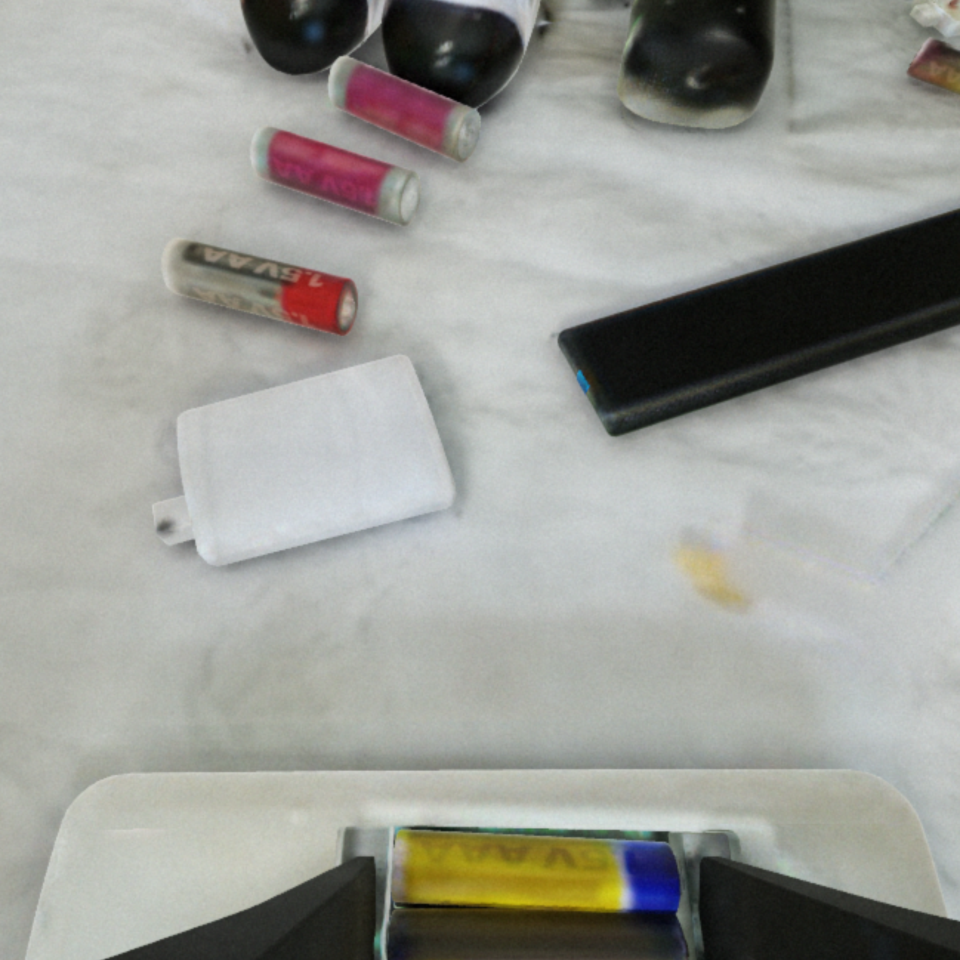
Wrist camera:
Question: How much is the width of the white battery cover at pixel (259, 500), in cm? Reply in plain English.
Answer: That'd be about 5.6 cm.

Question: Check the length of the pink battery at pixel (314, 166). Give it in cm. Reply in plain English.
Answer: Looks like 5.2 cm.

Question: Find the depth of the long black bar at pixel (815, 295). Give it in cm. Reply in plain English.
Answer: It's 15.6 cm away.

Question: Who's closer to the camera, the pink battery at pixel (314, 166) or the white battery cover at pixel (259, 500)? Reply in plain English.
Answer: The white battery cover is in front.

